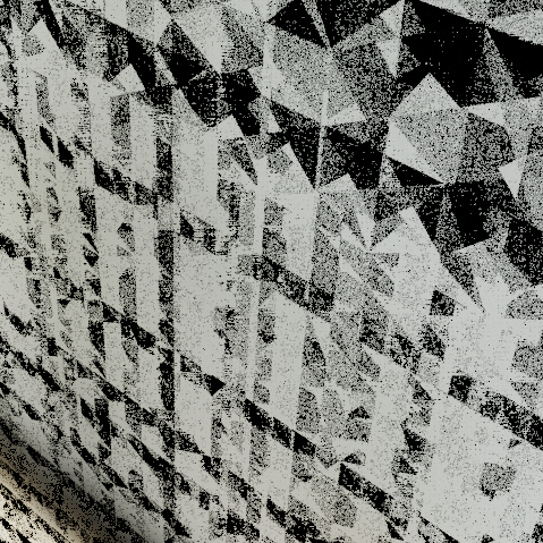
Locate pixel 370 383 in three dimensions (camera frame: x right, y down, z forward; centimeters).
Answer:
(6.1, 6.9, 67.4)

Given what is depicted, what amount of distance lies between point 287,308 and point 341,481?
113 millimetres

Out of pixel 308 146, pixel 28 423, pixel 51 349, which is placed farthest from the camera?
pixel 28 423

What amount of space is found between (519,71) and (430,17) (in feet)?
0.154

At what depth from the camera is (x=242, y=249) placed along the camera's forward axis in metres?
0.697

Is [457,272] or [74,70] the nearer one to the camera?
[457,272]

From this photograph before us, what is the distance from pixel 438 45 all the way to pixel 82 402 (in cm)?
49.6

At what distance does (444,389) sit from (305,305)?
9.5cm

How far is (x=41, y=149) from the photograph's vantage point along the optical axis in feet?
2.626

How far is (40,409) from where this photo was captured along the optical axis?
101.3 centimetres

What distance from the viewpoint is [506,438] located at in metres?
0.616

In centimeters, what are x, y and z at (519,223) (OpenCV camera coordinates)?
(11.1, -2.1, 49.3)

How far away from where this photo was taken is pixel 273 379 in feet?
2.427

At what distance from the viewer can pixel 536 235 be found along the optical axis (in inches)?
19.26

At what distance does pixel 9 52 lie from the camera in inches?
27.84

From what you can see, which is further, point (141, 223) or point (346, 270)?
point (141, 223)

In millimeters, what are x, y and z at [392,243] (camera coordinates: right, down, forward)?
(67, -16, 605)

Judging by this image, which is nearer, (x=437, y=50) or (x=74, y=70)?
(x=437, y=50)

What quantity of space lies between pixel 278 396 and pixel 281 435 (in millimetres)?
51

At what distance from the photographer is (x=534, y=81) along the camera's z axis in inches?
17.88

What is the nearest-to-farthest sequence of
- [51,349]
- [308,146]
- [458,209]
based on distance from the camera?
1. [458,209]
2. [308,146]
3. [51,349]

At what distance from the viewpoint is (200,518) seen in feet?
2.962

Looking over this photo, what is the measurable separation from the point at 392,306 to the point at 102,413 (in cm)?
31.8
